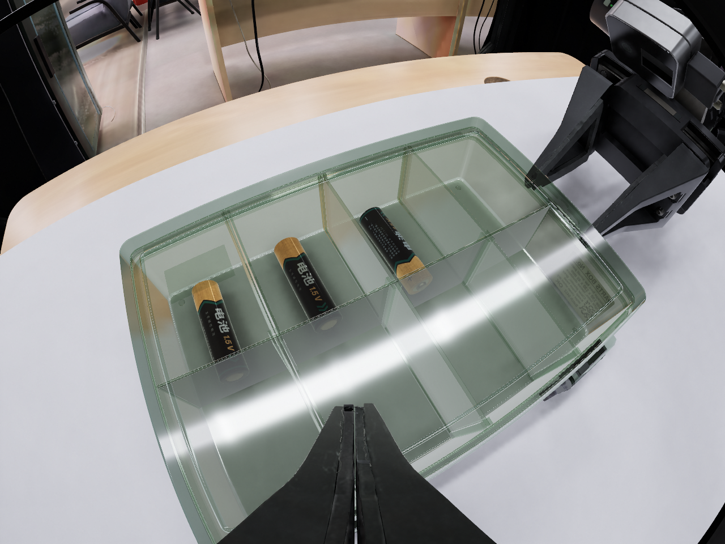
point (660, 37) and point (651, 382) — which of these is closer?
point (660, 37)

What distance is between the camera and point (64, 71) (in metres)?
0.883

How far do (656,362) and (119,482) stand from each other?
0.296 m

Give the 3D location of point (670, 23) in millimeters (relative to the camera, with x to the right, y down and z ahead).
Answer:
(127, -102, 81)

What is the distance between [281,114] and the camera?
0.291 meters

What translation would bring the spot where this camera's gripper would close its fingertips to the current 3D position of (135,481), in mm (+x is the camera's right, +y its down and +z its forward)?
(-102, 54, 27)

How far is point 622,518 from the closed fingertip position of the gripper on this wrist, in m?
0.157

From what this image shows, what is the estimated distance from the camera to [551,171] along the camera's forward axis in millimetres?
185

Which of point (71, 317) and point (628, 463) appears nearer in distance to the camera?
point (628, 463)

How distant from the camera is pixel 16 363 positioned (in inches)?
5.46

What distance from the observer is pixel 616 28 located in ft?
0.343

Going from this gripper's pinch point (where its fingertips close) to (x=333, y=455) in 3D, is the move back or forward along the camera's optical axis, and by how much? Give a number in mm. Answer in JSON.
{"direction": "back", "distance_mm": 30}

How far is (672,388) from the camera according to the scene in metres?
0.149

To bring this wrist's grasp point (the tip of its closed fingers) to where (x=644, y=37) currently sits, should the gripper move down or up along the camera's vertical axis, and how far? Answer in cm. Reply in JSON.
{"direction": "up", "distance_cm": 13.9}

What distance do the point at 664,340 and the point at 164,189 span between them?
34.3 centimetres

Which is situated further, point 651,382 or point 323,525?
point 651,382

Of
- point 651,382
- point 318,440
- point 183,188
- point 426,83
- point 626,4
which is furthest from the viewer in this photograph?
point 426,83

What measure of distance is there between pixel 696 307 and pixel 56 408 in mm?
415

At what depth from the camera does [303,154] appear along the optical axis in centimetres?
23.0

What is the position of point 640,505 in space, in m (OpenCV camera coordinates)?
(0.144, 0.121, 0.115)

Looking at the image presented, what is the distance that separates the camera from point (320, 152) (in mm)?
232

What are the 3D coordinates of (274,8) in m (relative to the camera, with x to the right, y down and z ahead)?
(-0.339, -1.016, 1.079)

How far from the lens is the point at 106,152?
0.268 m

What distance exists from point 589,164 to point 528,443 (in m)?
0.233

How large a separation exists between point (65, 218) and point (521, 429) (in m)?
0.319

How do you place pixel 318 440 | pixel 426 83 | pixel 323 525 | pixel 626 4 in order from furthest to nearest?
pixel 426 83
pixel 626 4
pixel 318 440
pixel 323 525

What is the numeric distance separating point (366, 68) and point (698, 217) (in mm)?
377
